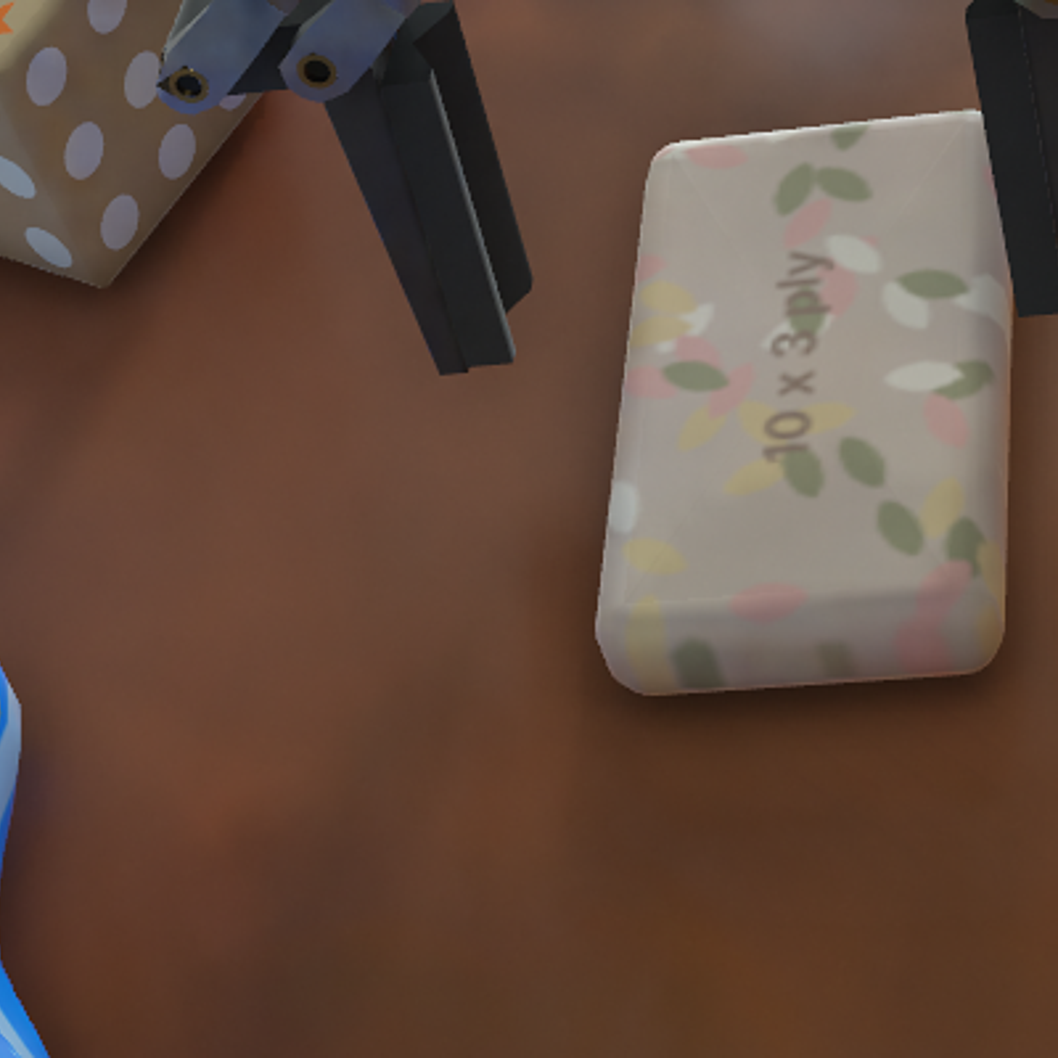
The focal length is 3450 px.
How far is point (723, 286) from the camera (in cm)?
55.6
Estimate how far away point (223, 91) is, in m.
0.505
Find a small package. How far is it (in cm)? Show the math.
Position in the image: (802, 300)
Edges: (622, 398), (1010, 407)
Span in pixels = sqrt((1010 - 622)**2 + (407 - 398)**2) = 388 px
Real span ~ 6.1 cm
Distance from the camera = focal length * real span / span in pixels = 3450 * 6.1 / 388 = 54.2 cm
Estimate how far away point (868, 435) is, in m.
0.528
